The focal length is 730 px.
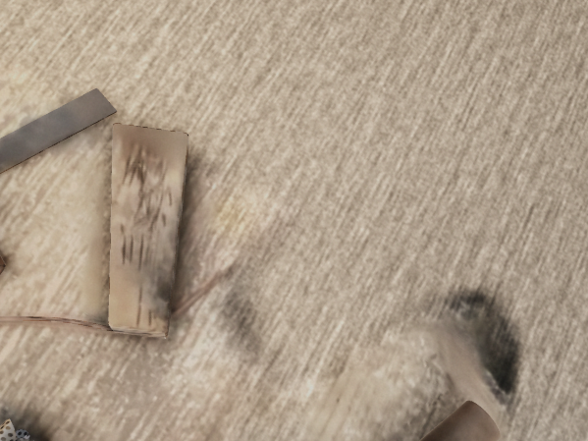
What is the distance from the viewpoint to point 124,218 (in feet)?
2.19

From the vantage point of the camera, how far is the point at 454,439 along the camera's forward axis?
2.060ft

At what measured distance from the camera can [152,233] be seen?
0.67m

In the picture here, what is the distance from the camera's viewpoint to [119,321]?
637 mm

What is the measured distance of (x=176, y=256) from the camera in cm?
67.7

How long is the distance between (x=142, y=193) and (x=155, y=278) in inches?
3.21

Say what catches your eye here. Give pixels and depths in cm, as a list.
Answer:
- dark grey metal bar (54, 129): 71.9 cm
- wooden block (150, 218): 67.2 cm

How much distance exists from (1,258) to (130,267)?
0.12m

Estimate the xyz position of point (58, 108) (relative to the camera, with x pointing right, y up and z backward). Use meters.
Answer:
(-0.231, 0.110, -0.727)

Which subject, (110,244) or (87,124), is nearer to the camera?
(110,244)

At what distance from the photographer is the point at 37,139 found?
713mm

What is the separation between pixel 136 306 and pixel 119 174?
127 millimetres

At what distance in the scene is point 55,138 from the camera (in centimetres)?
71.6

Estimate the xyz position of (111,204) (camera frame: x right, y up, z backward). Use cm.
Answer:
(-16.6, 1.4, -67.1)

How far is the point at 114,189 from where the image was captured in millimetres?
677

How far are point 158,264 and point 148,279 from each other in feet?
0.05
